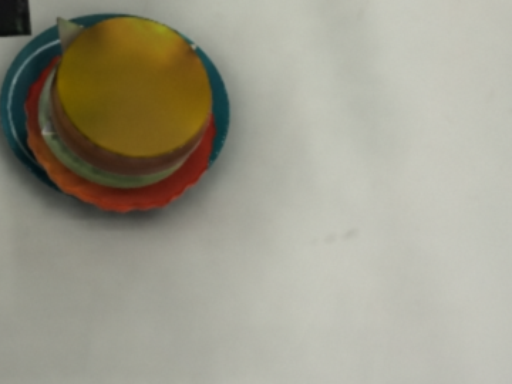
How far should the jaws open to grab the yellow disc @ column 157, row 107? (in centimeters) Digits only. 6.4
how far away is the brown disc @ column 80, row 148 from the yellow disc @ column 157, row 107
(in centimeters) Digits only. 3.7
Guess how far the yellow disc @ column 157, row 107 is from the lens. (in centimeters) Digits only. 68.0
